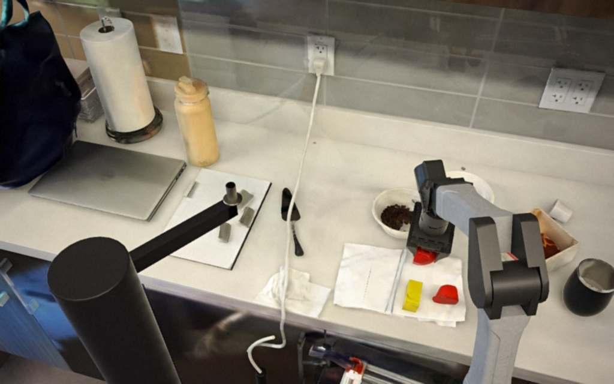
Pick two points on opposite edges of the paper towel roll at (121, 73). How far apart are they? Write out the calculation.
True size ≈ 13.3 cm
Edge pixels: (94, 82), (143, 67)
Size in pixels = √((143 − 94)² + (82 − 67)²) = 51 px
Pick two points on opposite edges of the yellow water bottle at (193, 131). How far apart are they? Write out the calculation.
True size ≈ 9.1 cm
Edge pixels: (181, 134), (215, 127)
Size in pixels = √((215 − 181)² + (134 − 127)²) = 35 px
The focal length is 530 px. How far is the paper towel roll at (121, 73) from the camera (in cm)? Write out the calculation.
Distance = focal length × true size / size in pixels = 530 × 13.3 / 51 = 138.2 cm
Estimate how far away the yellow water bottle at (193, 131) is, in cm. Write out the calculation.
Distance = focal length × true size / size in pixels = 530 × 9.1 / 35 = 137.8 cm
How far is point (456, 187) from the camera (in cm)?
89.8
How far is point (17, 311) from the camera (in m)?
1.60
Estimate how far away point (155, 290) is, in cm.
125.8
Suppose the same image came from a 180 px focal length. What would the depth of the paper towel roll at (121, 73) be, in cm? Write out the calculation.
Distance = focal length × true size / size in pixels = 180 × 13.3 / 51 = 46.9 cm
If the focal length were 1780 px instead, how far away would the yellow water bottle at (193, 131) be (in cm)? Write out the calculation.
Distance = focal length × true size / size in pixels = 1780 × 9.1 / 35 = 462.8 cm
